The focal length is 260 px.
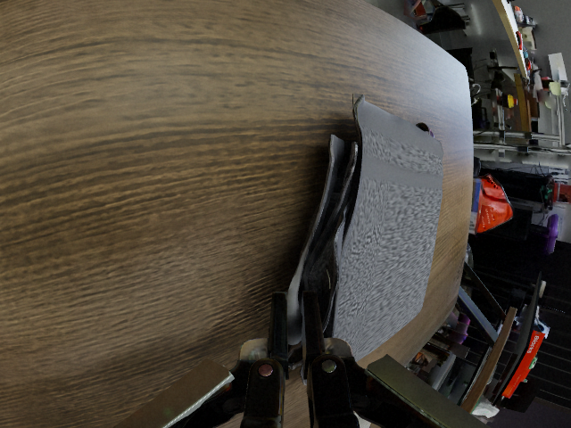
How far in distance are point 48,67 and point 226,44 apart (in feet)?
0.280

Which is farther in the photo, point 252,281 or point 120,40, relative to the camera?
point 252,281

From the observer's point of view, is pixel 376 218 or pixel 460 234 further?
pixel 460 234

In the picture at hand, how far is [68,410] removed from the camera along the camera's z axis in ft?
0.266

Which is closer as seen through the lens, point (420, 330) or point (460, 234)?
point (420, 330)

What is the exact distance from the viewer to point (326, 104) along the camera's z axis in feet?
0.496

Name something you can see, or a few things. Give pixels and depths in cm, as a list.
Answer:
- gray towel [389,246]: 17.6 cm

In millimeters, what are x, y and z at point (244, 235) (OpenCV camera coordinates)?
(-21, 11, 134)

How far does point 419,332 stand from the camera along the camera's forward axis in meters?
0.322

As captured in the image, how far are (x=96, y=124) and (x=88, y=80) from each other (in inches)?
0.79

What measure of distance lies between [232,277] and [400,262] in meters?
0.131

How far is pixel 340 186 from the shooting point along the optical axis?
16.2 cm

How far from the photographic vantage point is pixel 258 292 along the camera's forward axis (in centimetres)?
14.5

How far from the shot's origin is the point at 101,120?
8.5cm

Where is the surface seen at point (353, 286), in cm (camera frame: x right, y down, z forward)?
(4.3, 4.6, 15.6)

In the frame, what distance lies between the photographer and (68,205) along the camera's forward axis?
0.269 ft

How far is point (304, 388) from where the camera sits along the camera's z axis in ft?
0.618

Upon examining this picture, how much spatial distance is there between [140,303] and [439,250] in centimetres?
33.3
